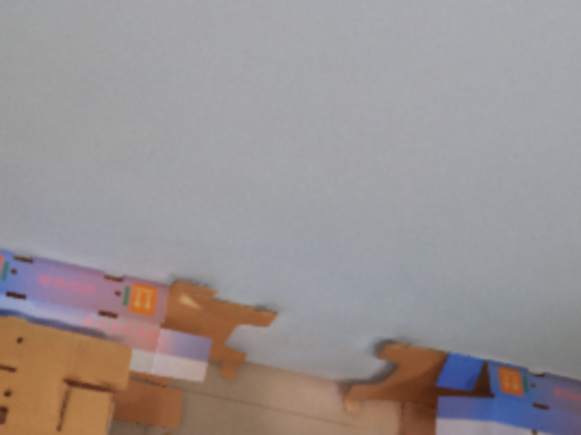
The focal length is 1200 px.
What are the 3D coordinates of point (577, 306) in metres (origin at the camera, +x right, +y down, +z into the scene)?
(0.531, 0.163, 2.275)

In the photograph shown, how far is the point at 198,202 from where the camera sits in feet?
6.747

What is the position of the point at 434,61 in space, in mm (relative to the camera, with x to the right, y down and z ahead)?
(204, -221, 1701)

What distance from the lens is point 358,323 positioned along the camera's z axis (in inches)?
94.30

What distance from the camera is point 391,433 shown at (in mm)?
2612

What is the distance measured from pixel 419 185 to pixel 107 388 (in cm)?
66.3

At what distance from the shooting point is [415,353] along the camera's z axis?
246.4cm

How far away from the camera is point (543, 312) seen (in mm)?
2305

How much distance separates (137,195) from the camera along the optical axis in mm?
2052

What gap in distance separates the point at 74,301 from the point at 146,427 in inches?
13.61

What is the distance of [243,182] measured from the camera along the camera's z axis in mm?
1996

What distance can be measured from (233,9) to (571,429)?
4.153 ft

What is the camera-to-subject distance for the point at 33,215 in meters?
2.129

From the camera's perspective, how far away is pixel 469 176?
1938 millimetres

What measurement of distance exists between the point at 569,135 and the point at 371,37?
0.369 metres

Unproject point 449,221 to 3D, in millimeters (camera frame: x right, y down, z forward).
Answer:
(269, 6, 2057)

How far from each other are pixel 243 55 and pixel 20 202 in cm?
59.6
